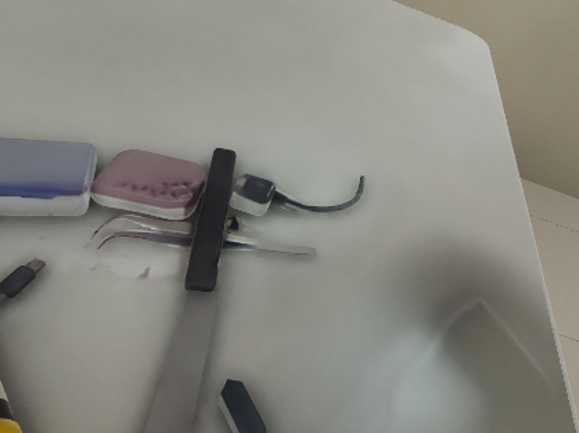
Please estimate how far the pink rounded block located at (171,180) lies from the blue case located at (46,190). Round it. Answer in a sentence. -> I'd say 6 cm.
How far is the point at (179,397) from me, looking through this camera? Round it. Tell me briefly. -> Looks like 17 cm.
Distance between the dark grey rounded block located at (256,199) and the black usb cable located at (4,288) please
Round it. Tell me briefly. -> Estimated: 13 cm.
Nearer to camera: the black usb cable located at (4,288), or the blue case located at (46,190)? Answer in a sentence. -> It looks like the black usb cable is nearer.
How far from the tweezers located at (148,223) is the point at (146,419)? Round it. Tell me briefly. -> Straight line: 10 cm.
